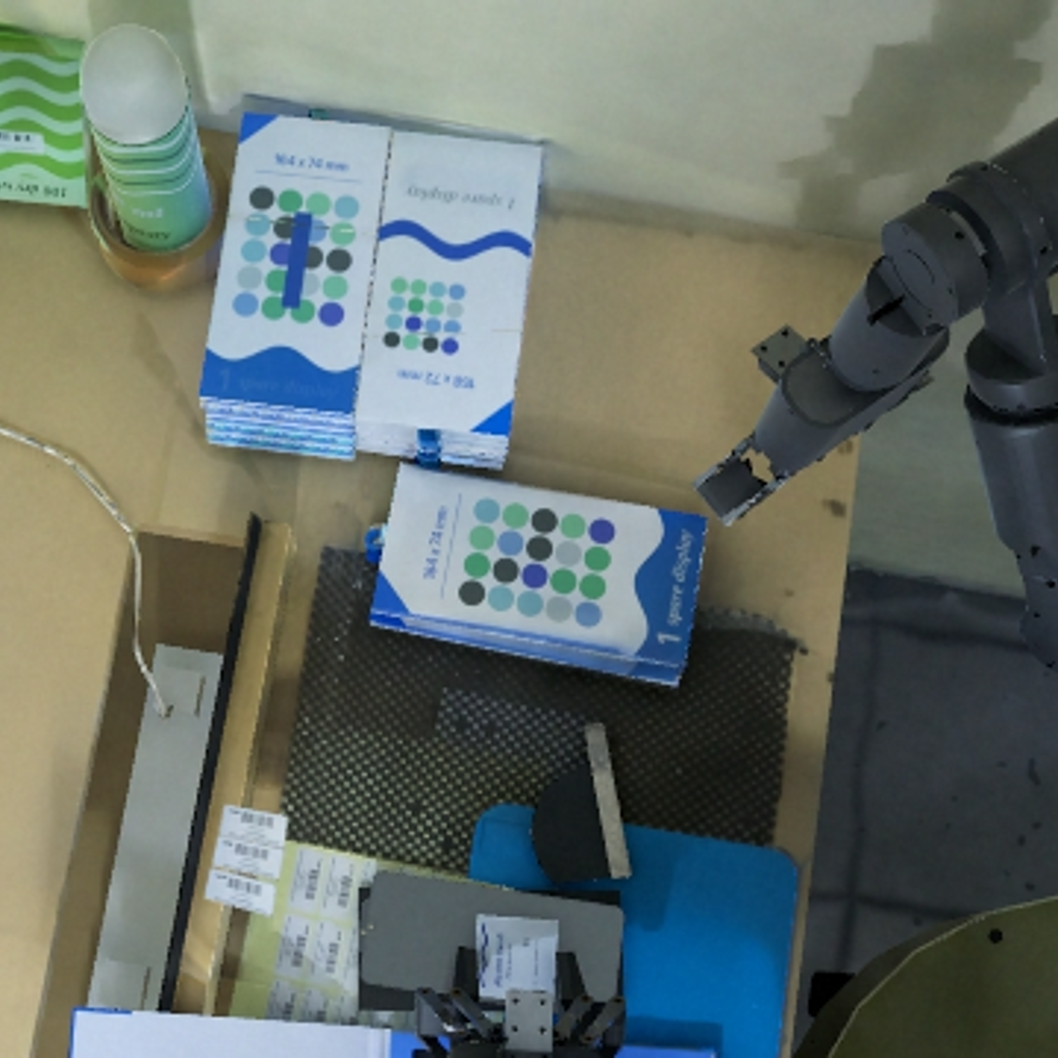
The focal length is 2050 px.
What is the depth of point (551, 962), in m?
1.319
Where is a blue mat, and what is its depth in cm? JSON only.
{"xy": [680, 941], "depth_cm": 133.6}
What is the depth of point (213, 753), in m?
1.319
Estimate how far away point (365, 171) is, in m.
1.407
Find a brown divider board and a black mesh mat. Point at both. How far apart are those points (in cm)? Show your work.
Brown divider board: pixel (254, 677), depth ≈ 134.3 cm
Black mesh mat: pixel (404, 765), depth ≈ 138.1 cm
Gap in the image plane ≈ 11.9 cm
Depth gap = 138.1 − 134.3 = 3.8 cm
Distance = √(gap in the image plane² + depth gap²) = √(11.9² + 3.8²) = 12.5 cm
